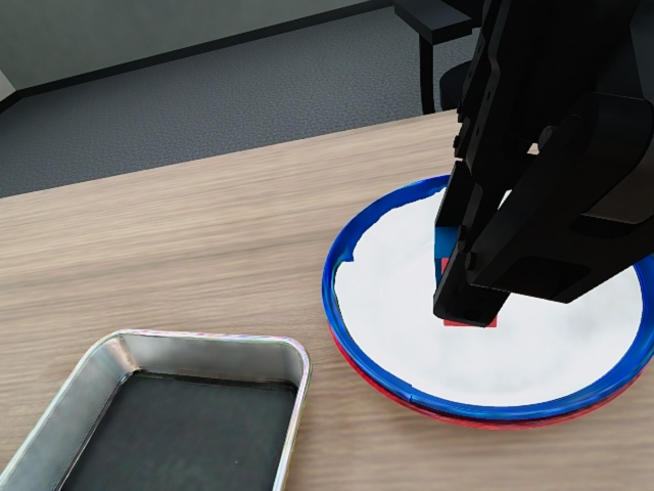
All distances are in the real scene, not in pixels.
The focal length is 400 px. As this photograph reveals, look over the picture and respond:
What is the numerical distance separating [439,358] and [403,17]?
84.5cm

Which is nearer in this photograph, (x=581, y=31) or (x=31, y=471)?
(x=581, y=31)

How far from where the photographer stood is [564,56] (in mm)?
76

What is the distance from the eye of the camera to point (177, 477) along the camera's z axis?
0.184 meters

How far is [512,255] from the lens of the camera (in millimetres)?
85

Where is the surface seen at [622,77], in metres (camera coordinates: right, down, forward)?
(0.048, -0.027, 0.065)

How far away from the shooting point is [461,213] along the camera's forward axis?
173 mm

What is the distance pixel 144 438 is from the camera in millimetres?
202

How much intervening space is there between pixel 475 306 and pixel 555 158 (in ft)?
0.250

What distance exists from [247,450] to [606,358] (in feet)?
0.510

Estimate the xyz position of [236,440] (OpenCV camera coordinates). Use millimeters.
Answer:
(-43, 93, 190)

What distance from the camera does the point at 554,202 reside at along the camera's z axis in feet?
0.221

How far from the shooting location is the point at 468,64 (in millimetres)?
1058

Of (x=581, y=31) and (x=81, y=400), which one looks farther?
(x=81, y=400)

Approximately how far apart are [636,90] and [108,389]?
257 mm

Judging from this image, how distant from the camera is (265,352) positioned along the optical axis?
20.0cm

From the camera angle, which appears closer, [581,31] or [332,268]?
[581,31]
